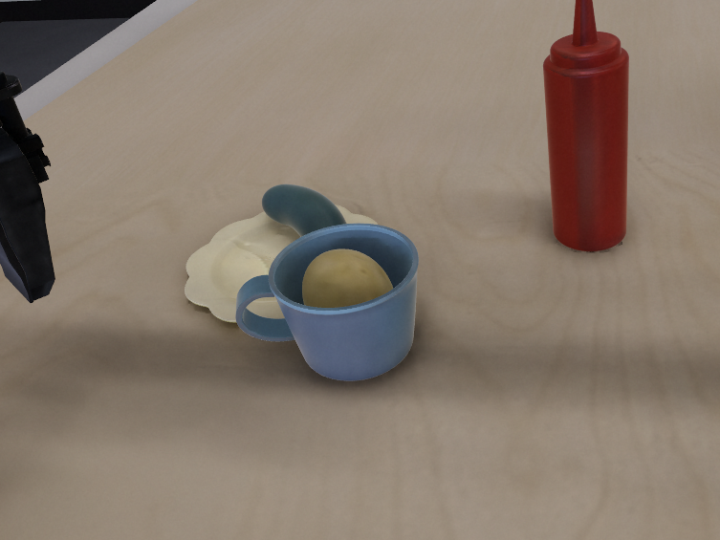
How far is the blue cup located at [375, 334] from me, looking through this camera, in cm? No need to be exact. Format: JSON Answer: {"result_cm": 26}
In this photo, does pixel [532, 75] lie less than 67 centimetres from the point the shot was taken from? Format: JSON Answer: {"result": true}
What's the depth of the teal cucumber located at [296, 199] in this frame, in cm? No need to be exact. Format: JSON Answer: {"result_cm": 35}
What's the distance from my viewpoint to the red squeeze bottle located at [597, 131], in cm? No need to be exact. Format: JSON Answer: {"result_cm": 29}
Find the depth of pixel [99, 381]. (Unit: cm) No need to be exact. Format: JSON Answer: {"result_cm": 30}
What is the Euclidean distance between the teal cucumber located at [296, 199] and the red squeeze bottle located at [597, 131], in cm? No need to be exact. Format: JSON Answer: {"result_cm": 14}
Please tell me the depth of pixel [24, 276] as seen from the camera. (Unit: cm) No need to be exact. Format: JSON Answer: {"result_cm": 23}
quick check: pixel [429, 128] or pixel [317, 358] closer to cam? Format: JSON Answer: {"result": "pixel [317, 358]"}
